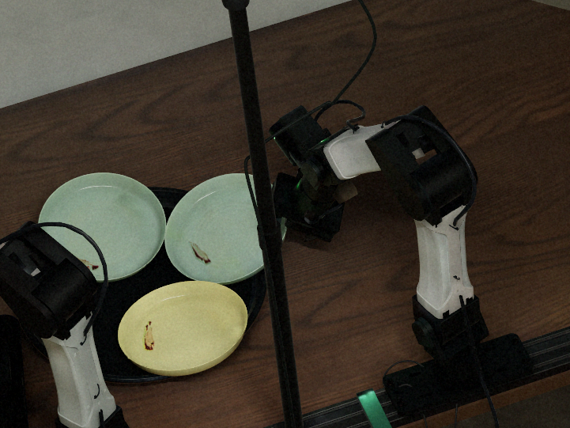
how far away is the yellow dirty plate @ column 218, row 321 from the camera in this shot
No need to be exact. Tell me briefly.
The depth is 443 cm.

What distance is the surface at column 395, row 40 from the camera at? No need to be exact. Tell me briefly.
I'd say 480 cm.

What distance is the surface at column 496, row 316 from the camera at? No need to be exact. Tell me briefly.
The depth is 443 cm.

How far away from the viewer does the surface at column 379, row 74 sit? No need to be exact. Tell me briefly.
The camera is 476 cm from the surface at column 379, row 74.

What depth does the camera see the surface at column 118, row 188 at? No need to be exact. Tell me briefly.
It's 460 cm away.

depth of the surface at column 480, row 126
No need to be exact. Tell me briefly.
It's 467 cm away.

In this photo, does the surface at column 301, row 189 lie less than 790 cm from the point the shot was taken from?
Yes

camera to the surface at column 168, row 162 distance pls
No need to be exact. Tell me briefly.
About 467 cm from the camera.

